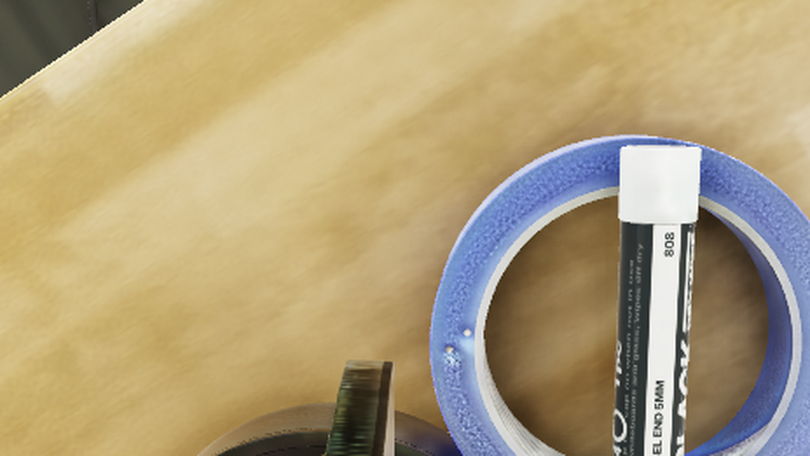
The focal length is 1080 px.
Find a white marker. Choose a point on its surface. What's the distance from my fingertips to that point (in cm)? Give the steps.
Where the fingertips would meet: at (648, 396), depth ≈ 17.1 cm
White marker: at (660, 278), depth ≈ 24.8 cm
Ahead = object depth - fingertip depth = 24.8 - 17.1 = 7.7 cm
Right of the fingertips ≈ 1.7 cm
Down from the fingertips ≈ -2.4 cm
Distance = √(ahead² + right² + down²) = √(7.7² + 1.7² + (-2.4)²) = 8.2 cm
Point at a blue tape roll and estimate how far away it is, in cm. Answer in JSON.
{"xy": [466, 399], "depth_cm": 27.3}
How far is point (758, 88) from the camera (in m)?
0.28
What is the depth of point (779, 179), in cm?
28.4
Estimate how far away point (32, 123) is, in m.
0.29
